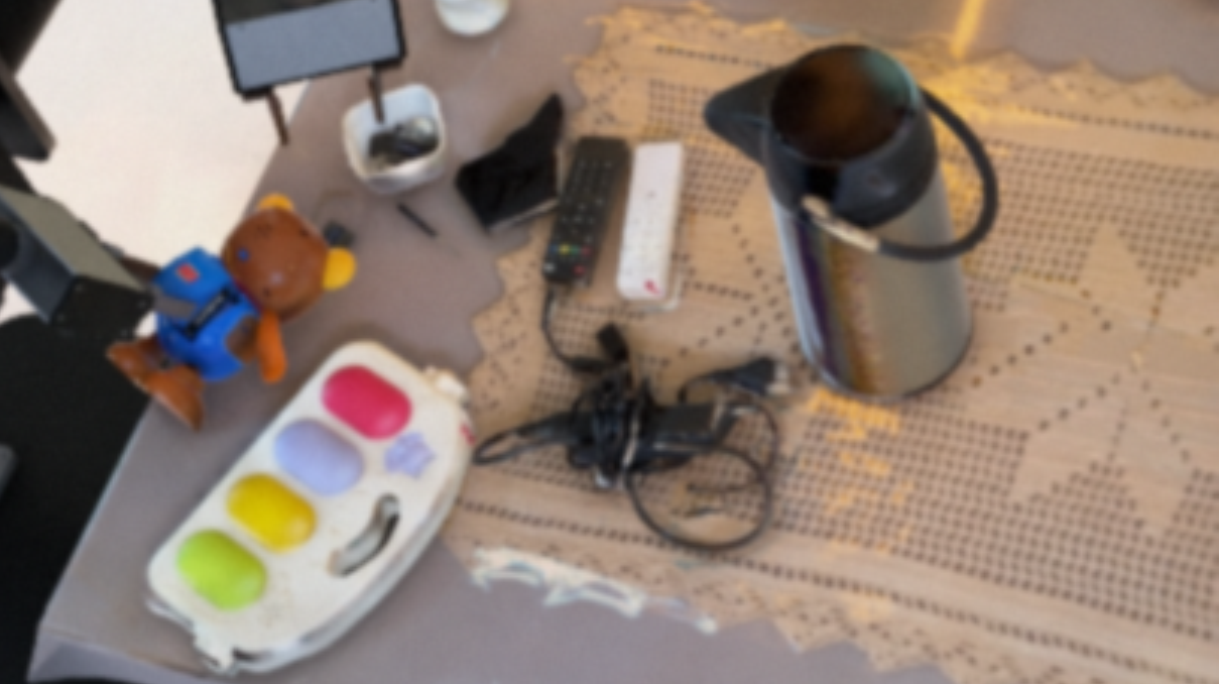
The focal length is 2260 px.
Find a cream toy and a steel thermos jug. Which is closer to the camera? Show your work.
Cream toy: at (282, 570), depth ≈ 174.3 cm
Steel thermos jug: at (857, 204), depth ≈ 153.0 cm
Comparison: 153.0 < 174.3
Closer: steel thermos jug
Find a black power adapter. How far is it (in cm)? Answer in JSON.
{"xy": [691, 428], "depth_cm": 169.8}
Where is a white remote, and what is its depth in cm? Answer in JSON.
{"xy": [654, 198], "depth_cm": 186.4}
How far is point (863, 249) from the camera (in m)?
1.569
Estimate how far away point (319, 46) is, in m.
1.780
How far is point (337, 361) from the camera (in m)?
1.842
